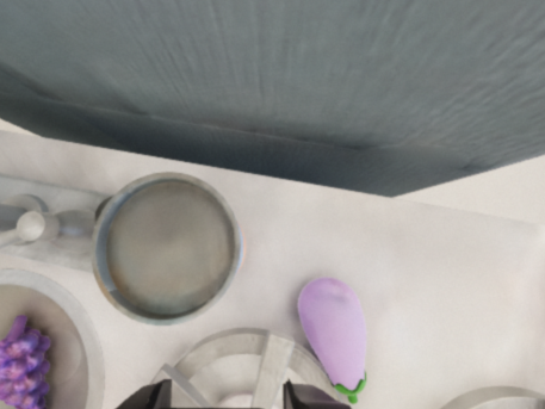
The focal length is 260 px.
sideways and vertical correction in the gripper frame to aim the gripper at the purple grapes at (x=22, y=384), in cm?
It's 16.9 cm to the left and 4.3 cm down in the gripper's frame.
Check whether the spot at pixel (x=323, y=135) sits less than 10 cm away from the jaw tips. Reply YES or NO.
NO.
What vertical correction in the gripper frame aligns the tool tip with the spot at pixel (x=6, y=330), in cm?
The gripper's vertical error to the spot at pixel (x=6, y=330), expressed in its own frame, is 1.2 cm down.
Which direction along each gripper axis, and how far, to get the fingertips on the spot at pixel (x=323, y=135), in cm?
The TCP reaches the spot at pixel (x=323, y=135) after a tool-frame translation of 7.9 cm to the right, 16.5 cm up and 10.5 cm forward.
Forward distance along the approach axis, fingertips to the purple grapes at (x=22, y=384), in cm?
9.8 cm along the approach axis.
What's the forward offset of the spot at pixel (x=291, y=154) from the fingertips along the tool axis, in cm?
Approximately 17.6 cm.
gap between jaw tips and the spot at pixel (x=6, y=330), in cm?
Looks like 24.4 cm.
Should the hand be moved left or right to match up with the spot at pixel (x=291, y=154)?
Hmm, right.
